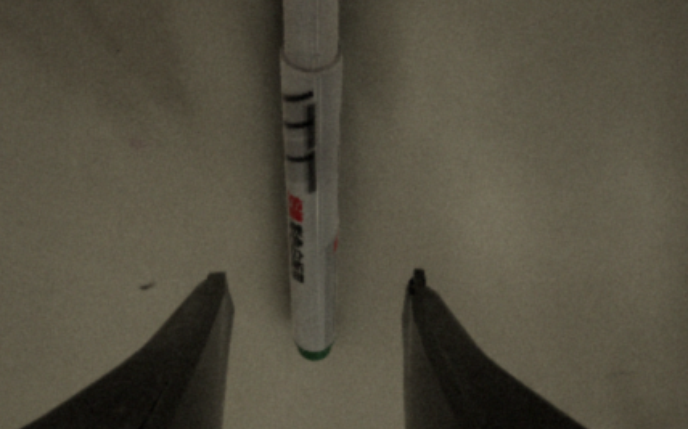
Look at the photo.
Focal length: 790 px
Quick one: depth of the white pen located at (317, 7) (millimetres)? Digits only.
Answer: 114
between the spot at (499, 201) and the spot at (304, 105) which is further from camera
Answer: spot at (499, 201)
So is the spot at (386, 299) further from the camera than 100mm, would you say?
Answer: Yes
Tell me the distance from the camera to the spot at (571, 82). Answer in millimetres. Digits only.
Answer: 139
